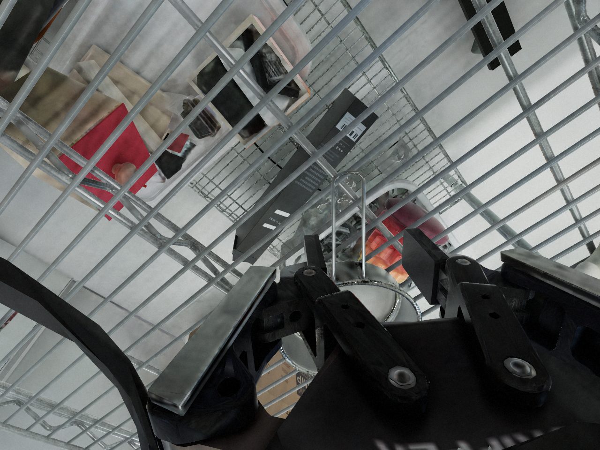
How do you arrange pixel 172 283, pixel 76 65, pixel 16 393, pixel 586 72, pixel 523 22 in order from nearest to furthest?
pixel 586 72 < pixel 16 393 < pixel 76 65 < pixel 523 22 < pixel 172 283

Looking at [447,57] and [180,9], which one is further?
[447,57]

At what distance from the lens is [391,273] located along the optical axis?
0.70 meters

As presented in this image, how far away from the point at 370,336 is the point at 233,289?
0.05 metres

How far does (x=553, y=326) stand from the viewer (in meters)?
0.11

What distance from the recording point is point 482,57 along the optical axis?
81.7 cm

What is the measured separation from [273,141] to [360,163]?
29.51 inches

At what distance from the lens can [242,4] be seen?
1.581ft

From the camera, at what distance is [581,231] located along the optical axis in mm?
229

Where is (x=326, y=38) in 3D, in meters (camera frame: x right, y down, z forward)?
(0.012, -0.086, 0.150)

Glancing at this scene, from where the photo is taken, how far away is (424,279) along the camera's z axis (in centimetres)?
14.3

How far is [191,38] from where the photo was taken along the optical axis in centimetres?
14.6

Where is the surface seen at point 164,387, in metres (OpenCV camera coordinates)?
(-0.030, 0.036, 0.071)

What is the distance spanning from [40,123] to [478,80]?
93.9cm

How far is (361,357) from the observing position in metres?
0.08

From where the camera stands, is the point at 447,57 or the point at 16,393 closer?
the point at 16,393

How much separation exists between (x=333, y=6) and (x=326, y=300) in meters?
0.70
